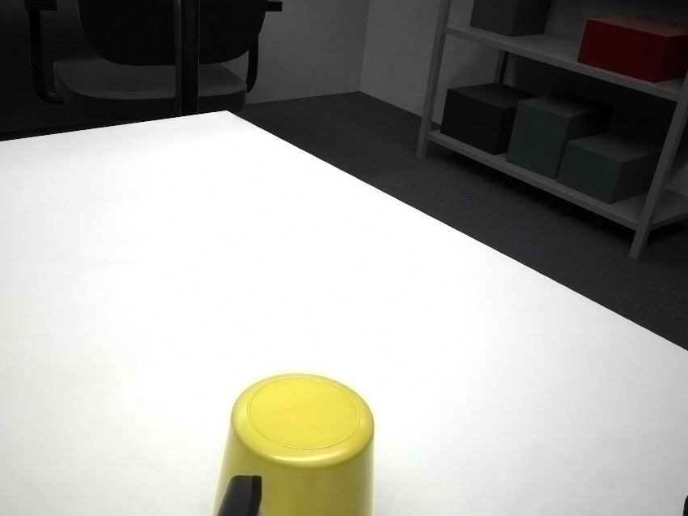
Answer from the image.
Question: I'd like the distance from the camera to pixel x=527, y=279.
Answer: Roughly 60.9 cm.

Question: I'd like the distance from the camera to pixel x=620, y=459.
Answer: Roughly 42.5 cm.

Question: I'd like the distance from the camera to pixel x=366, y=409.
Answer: Roughly 30.8 cm.

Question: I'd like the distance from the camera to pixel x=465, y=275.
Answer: Roughly 60.5 cm.

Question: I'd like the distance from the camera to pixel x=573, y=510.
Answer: Roughly 38.5 cm.

